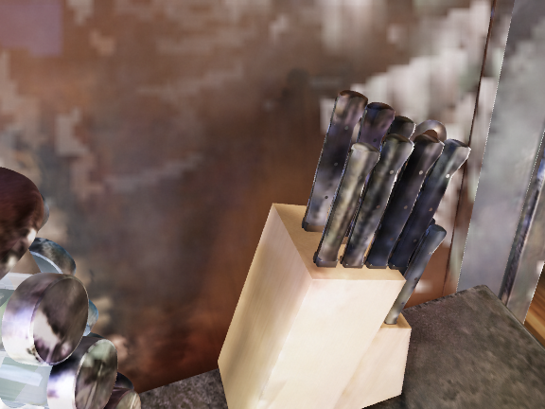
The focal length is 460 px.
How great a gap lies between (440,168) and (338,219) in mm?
86

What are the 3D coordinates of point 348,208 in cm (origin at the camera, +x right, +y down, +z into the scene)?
(5.6, 0.3, 33.6)

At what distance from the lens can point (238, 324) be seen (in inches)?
19.00

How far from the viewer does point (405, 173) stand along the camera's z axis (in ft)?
1.111

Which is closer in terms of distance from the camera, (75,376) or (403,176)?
(75,376)

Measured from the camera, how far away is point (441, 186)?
13.82 inches

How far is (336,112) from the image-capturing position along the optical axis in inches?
13.79

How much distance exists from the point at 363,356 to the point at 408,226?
0.140 meters

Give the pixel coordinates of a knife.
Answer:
[343,198]

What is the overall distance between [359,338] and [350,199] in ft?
0.475

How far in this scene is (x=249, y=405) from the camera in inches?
17.13

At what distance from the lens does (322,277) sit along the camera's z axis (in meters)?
0.352

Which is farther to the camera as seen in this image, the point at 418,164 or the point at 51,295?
the point at 418,164

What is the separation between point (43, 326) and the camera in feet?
0.748

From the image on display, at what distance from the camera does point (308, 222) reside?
40.1cm

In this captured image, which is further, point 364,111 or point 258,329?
point 258,329

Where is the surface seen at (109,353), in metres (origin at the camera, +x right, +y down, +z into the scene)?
(-0.100, 0.092, 0.287)

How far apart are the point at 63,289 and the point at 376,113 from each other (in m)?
0.235
